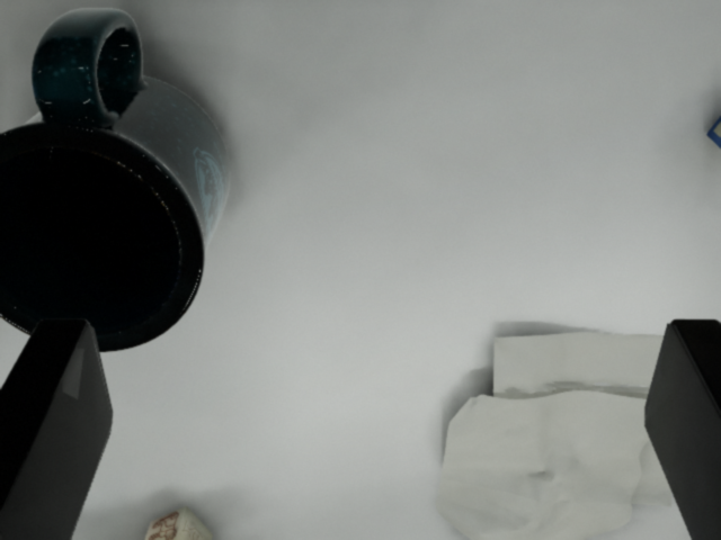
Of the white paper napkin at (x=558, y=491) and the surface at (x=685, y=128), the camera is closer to the surface at (x=685, y=128).
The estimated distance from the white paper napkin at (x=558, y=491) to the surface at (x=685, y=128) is 22.4 centimetres.
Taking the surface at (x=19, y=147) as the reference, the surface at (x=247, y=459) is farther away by 19.1 centimetres.
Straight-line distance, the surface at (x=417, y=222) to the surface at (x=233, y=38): 12.8 centimetres.
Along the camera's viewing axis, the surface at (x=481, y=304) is 44.5 centimetres out.
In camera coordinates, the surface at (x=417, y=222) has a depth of 42.3 centimetres.
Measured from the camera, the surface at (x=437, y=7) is 37.2 centimetres away.
